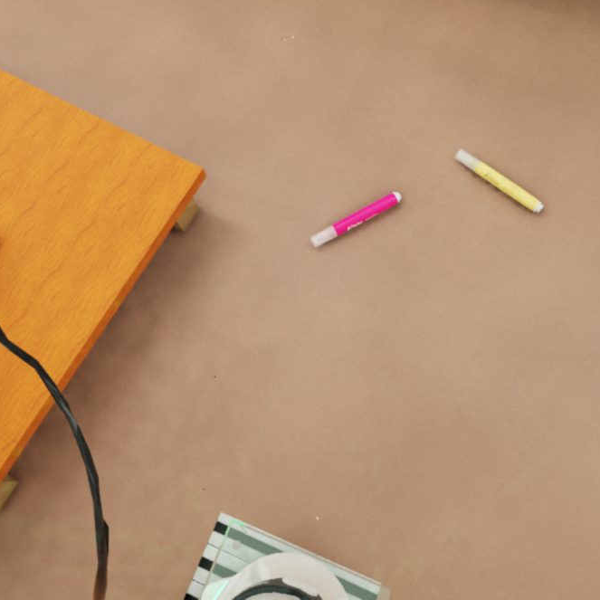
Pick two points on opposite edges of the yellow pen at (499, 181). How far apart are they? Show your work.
Actual size ≈ 10.1 cm
Edges: (477, 166), (541, 209)
Size in the image = √((541 − 477)² + (209 − 166)²) = 77 px
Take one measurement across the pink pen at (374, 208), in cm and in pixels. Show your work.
Actual size ≈ 9.9 cm
Edges: (335, 230), (399, 195)
Size in the image = √((399 − 335)² + (230 − 195)²) = 73 px
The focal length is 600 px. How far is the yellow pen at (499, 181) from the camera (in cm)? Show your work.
Distance from the camera = focal length × actual size / size in the image = 600 × 10.1 / 77 = 78.7 cm
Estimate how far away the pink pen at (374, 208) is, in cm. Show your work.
Distance from the camera = focal length × actual size / size in the image = 600 × 9.9 / 73 = 81.4 cm
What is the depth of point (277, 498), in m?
0.702
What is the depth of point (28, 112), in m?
0.785
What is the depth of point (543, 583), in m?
0.658
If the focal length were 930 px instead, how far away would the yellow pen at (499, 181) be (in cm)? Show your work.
Distance from the camera = focal length × actual size / size in the image = 930 × 10.1 / 77 = 122.0 cm
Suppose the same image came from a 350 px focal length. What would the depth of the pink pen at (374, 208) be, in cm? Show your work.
Distance from the camera = focal length × actual size / size in the image = 350 × 9.9 / 73 = 47.5 cm
